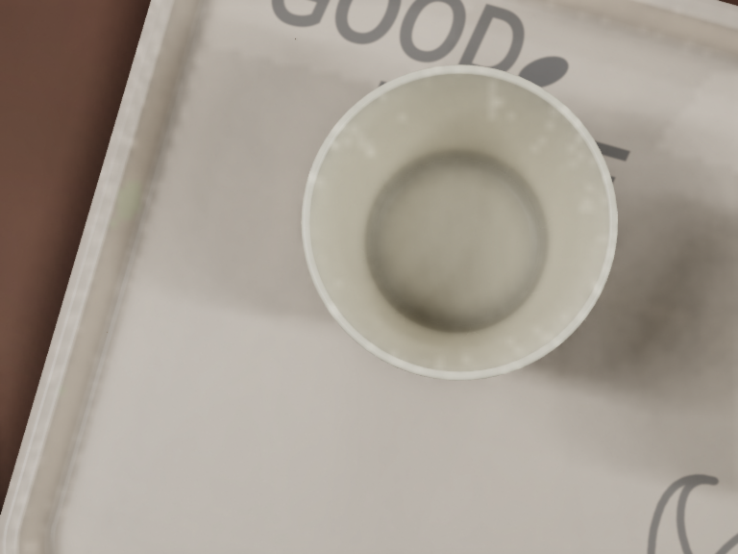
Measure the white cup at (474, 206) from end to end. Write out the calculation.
True size ≈ 7.8 cm
Edge pixels: (348, 334), (571, 110)
Apparent size = sqrt((571 - 348)^2 + (334 - 110)^2) = 316 px
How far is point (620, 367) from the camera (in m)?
0.700
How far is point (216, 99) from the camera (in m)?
0.707
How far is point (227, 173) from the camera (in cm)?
70.6
